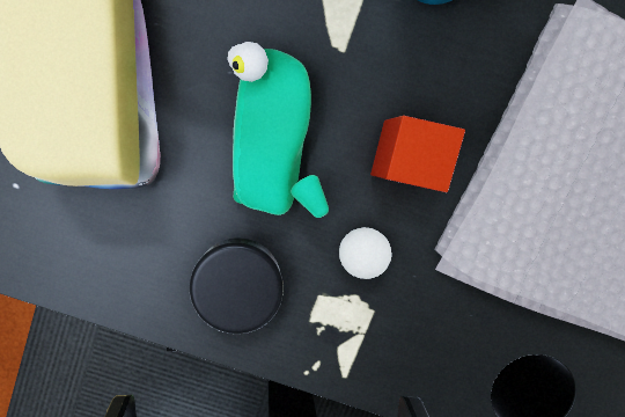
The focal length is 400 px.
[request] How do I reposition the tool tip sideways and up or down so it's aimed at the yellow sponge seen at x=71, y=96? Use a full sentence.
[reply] Depth aside, aligning with the yellow sponge seen at x=71, y=96 needs a move of 11.4 centimeters left and 9.8 centimeters up.
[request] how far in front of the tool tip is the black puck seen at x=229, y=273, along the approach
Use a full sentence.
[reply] Along where the gripper points, the separation between its tips and the black puck seen at x=229, y=273 is 15.0 centimeters.
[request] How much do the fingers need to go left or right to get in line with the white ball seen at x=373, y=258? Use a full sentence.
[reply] Taken left-right from the claw, the white ball seen at x=373, y=258 is located 7.6 centimeters right.
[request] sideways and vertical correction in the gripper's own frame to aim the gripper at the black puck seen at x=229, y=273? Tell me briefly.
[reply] Move 2.7 centimeters left and 2.9 centimeters down.
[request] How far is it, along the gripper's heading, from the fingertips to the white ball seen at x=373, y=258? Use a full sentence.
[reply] Looking down the gripper's axis, the fingertips are behind the white ball seen at x=373, y=258 by 14.4 centimeters.
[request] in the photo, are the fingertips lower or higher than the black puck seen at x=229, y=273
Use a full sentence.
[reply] In the photo, the fingertips appear lower than the black puck seen at x=229, y=273.
